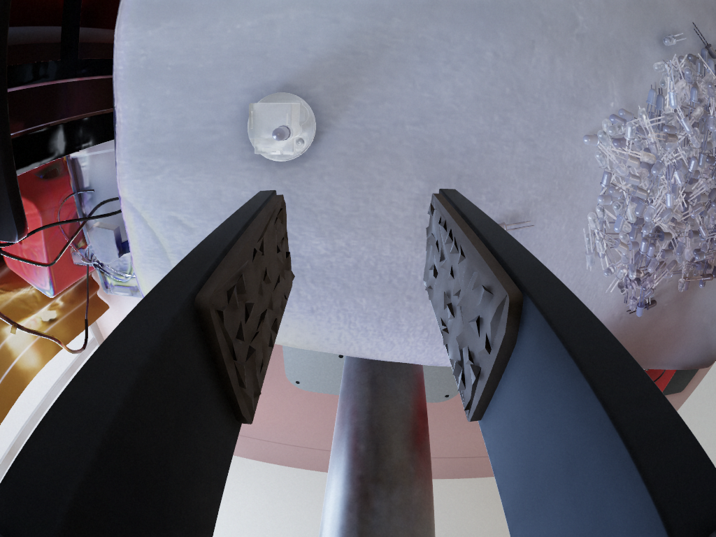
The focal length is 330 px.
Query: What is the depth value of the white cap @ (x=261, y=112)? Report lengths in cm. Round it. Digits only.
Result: 11
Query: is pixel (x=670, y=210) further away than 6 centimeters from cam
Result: Yep.
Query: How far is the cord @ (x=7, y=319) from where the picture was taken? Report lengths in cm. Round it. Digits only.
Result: 27
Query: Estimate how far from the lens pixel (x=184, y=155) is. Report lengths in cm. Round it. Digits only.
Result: 14
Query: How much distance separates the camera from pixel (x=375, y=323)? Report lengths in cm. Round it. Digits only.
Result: 17
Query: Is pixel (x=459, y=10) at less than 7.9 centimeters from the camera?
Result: Nope.
